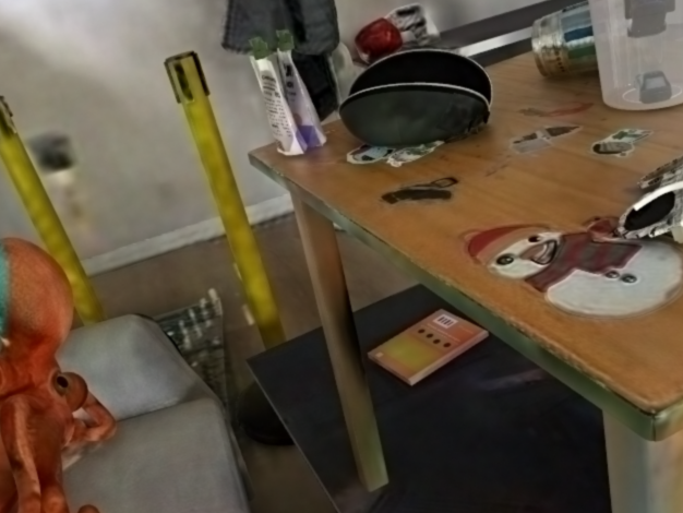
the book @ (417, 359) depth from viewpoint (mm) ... 1259
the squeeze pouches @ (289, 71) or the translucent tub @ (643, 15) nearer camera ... translucent tub
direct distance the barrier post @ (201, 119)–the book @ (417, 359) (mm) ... 734
